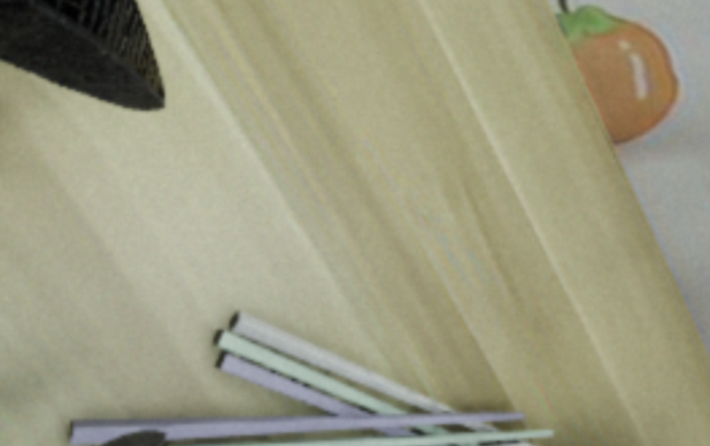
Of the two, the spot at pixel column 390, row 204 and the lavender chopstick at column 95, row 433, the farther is the spot at pixel column 390, row 204.
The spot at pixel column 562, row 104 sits 42.6 centimeters from the camera.
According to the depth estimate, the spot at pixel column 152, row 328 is 26.3 centimeters from the camera.
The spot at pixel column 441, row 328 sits 35.0 centimeters from the camera.
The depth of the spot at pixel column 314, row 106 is 31.7 centimeters.
